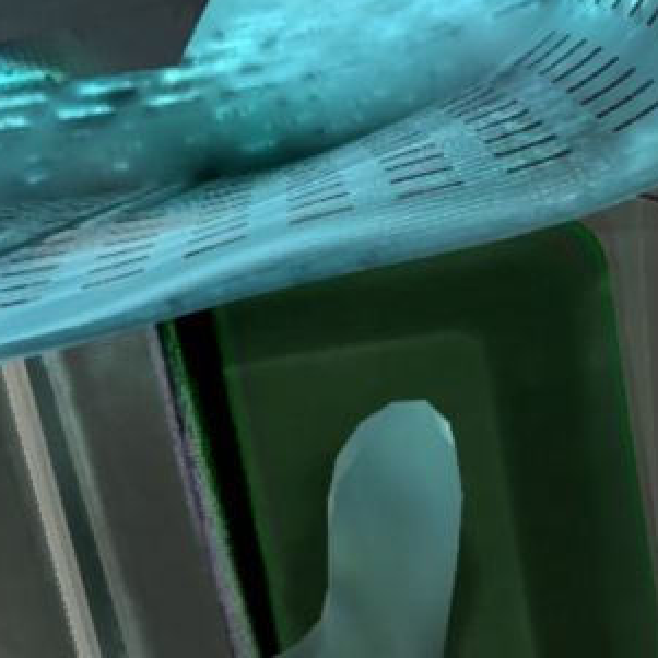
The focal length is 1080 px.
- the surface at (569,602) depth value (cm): 25.1
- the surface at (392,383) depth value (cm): 23.1
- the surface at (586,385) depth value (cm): 23.1
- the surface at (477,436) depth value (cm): 23.6
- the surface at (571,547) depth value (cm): 24.6
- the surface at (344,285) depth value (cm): 22.4
